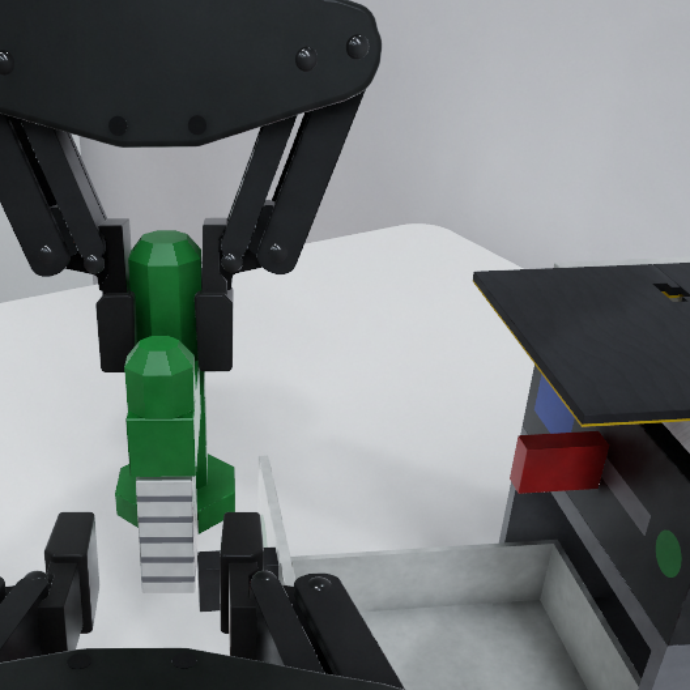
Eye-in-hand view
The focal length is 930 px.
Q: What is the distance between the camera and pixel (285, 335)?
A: 26.5 inches.
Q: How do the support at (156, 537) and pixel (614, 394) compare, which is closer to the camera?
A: The support at (156, 537).
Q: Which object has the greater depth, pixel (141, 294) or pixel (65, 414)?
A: Pixel (65, 414).
